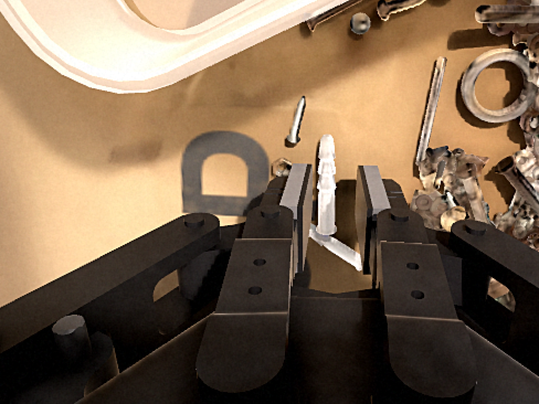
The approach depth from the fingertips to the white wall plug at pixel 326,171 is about 0.012 meters.
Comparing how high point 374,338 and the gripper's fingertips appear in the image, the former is lower.
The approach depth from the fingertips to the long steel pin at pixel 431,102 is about 0.016 meters.
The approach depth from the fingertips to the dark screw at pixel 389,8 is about 0.012 meters.
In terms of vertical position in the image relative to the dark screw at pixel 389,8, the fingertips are further down.
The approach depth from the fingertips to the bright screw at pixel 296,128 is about 0.014 meters.
